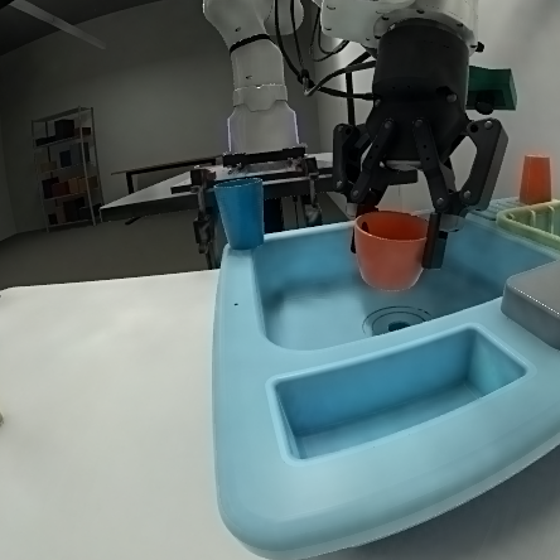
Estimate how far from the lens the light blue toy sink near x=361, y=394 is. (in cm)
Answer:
around 13.8 cm
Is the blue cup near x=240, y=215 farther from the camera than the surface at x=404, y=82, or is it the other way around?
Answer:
the blue cup near x=240, y=215
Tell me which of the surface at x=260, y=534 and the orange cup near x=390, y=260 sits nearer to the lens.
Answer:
the surface at x=260, y=534
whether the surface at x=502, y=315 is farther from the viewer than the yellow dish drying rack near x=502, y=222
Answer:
no
